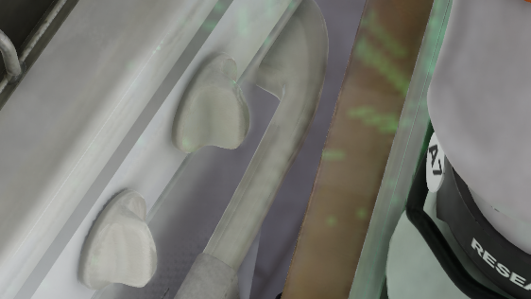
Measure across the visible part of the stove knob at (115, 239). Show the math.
Physical span: about 3.3 cm
Opposite edges: (86, 241), (152, 237)
Span in the image = sqrt((152 - 86)^2 + (241 - 237)^2) = 66 px
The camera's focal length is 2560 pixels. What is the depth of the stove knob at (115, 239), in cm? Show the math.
Depth = focal length * physical span / span in the image = 2560 * 3.3 / 66 = 128.0 cm
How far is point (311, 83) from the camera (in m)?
1.407
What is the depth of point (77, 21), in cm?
128.1
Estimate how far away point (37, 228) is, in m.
1.230
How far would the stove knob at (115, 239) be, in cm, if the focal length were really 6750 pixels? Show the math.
Depth = focal length * physical span / span in the image = 6750 * 3.3 / 66 = 337.5 cm
